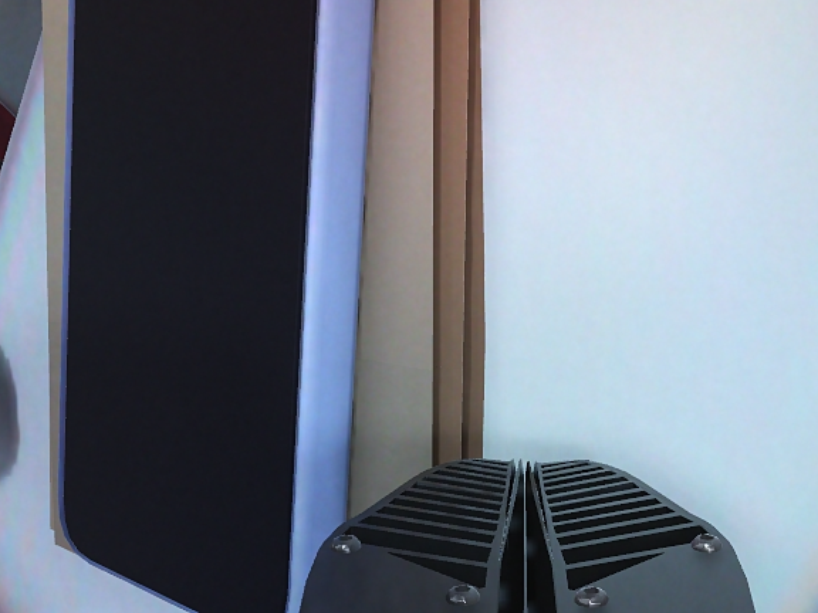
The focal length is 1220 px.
camera view, up or down, to get the fingers pointed at point (530, 439)
Up.
Horizontal alignment with point (229, 190) requires moving which way, left or right?
Left.
For alignment with point (530, 439), what lateral step should the arm take?
Right: 0.1 centimeters.
How far ahead of the fingertips is point (530, 439), measured along the gripper's pointing direction?
Approx. 1.3 centimeters.
depth of point (229, 190)
Approx. 21.4 centimeters.
Teleop check: in the wrist view, should I jog up or down to line up with point (229, 190), and how far?
Up: 5.1 centimeters.
